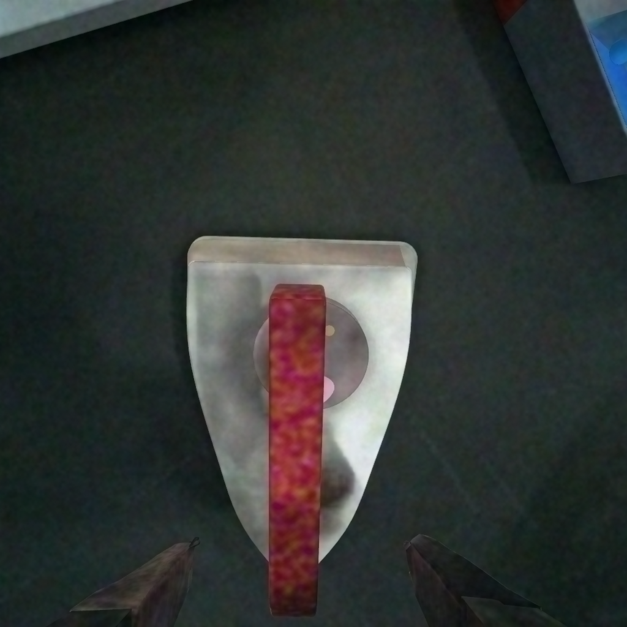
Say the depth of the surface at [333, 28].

122 millimeters

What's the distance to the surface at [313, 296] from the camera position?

67 millimeters

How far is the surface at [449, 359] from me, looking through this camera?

146 millimeters

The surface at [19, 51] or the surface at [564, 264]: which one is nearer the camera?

The surface at [19, 51]

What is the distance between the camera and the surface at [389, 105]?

127 millimeters

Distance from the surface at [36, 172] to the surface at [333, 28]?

111 millimeters

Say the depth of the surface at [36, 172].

131 millimeters

